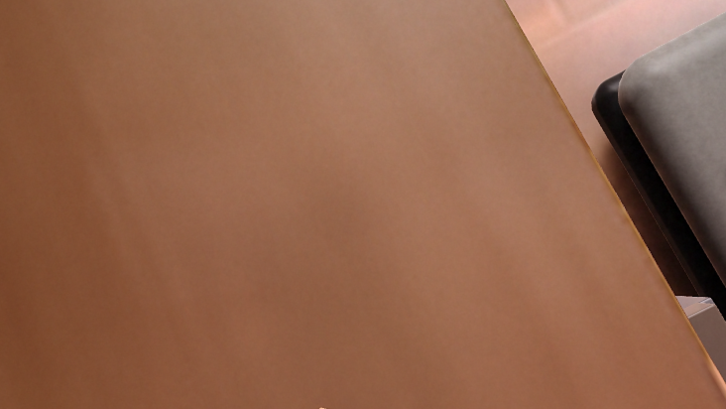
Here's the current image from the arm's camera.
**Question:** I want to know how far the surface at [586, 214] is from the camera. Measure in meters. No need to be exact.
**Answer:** 0.20 m

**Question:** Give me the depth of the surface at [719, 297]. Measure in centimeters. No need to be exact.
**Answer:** 75 cm

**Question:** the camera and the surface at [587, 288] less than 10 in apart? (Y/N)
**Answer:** Y

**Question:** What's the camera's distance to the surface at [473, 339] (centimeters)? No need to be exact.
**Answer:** 20 cm

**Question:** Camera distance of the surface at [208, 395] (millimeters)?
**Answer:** 211 mm

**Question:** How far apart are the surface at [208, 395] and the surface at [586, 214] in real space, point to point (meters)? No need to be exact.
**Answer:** 0.12 m

